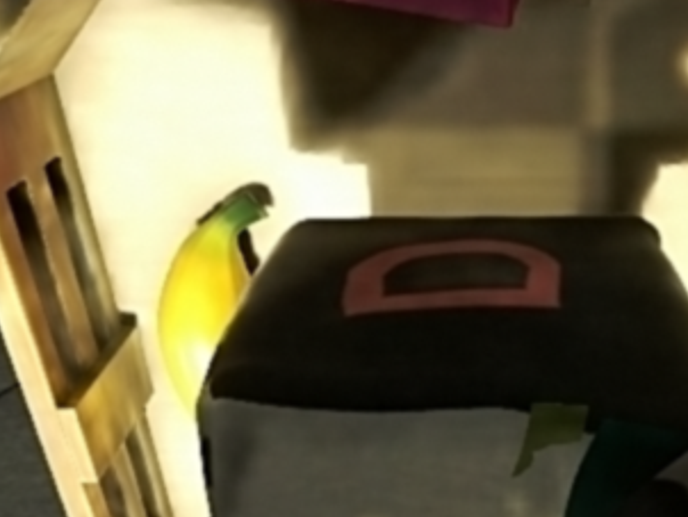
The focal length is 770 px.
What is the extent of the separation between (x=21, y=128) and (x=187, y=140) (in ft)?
0.15

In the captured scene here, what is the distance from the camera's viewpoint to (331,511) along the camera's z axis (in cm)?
11.3

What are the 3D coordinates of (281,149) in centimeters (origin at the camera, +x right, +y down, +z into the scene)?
(-1.8, -3.5, 25.6)

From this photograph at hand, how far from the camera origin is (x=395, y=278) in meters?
0.14

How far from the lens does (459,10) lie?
0.16 m

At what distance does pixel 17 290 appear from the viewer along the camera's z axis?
0.24 m

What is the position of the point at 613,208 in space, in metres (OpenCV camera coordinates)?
(0.090, -0.017, 0.246)

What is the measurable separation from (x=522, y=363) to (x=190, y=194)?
0.582 ft

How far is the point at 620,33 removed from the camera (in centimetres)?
22.2

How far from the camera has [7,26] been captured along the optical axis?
20.2 centimetres

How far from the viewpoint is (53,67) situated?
25.3 cm

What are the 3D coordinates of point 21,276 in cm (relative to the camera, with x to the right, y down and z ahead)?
(-8.8, 0.6, 23.9)

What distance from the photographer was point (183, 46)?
247 mm

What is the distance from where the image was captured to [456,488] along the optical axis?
0.360 ft
